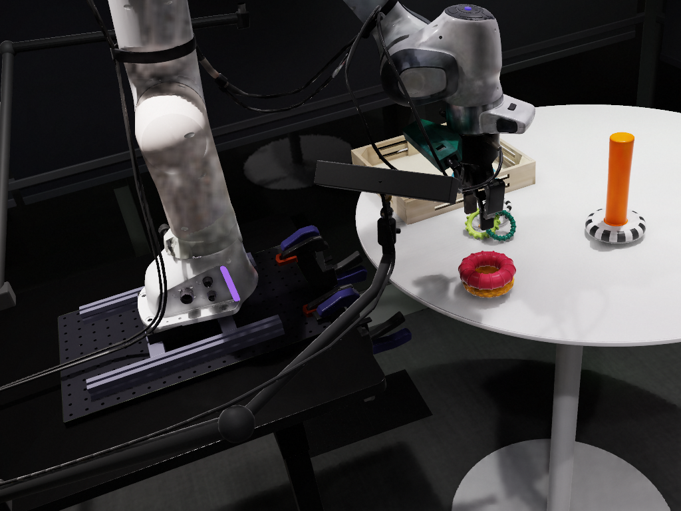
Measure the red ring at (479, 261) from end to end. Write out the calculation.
Physical span ≈ 9.6 cm
Edge pixels: (458, 270), (515, 270)
Span in pixels = 515 - 458 = 57 px
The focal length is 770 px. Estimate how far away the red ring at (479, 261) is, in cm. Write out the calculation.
Depth = focal length × physical span / span in pixels = 770 × 9.6 / 57 = 129.7 cm
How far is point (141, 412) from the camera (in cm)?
121.9
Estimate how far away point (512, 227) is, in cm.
144.1
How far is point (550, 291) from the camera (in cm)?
129.6
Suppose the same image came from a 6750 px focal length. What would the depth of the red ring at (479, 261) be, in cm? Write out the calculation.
Depth = focal length × physical span / span in pixels = 6750 × 9.6 / 57 = 1136.8 cm
